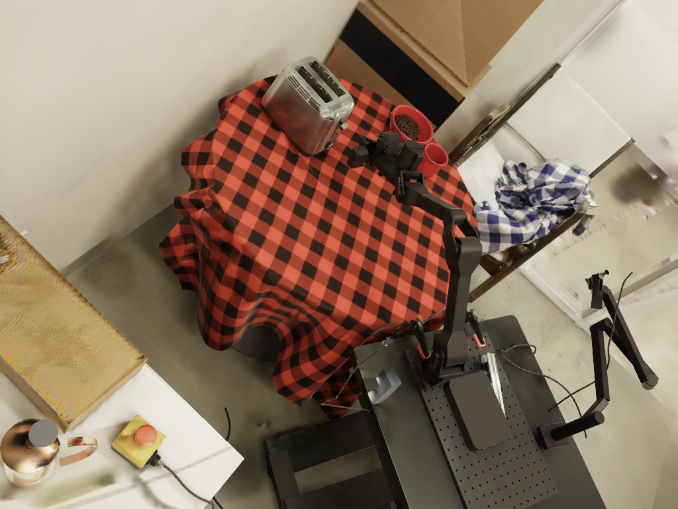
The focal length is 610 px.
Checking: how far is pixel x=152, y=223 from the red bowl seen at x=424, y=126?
1.09 meters
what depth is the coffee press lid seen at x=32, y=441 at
0.98 meters
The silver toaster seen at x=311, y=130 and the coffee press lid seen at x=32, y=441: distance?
1.11 meters
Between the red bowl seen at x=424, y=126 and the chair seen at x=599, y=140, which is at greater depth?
The chair
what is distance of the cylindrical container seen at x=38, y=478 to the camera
1.07 meters
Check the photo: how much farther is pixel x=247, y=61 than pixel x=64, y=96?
0.66 meters
